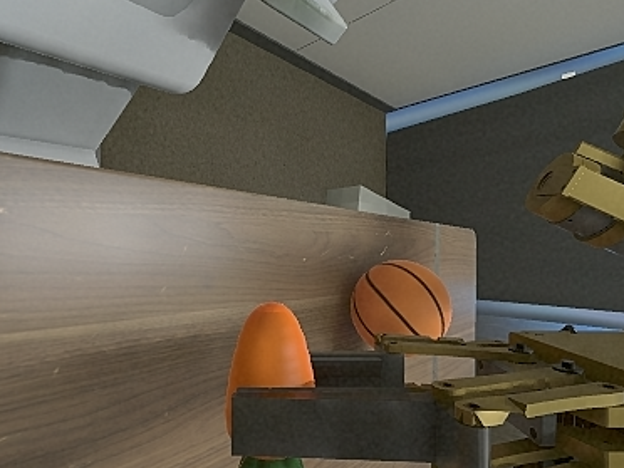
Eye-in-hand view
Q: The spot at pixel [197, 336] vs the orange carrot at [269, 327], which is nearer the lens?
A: orange carrot at [269, 327]
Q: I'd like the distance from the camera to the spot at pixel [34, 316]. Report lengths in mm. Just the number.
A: 215
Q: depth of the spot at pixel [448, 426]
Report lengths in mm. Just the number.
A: 120
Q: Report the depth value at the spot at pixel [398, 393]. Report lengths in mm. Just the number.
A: 137
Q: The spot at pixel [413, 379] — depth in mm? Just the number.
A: 614
